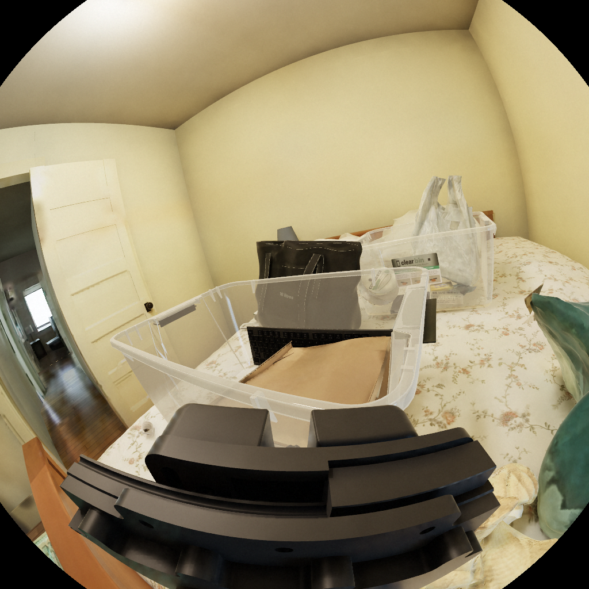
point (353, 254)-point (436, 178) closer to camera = point (353, 254)
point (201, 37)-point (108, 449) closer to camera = point (108, 449)
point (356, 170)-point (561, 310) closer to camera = point (561, 310)
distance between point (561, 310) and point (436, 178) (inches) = 33.2
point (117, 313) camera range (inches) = 56.3
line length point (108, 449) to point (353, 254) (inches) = 33.9
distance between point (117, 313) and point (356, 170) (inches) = 77.2
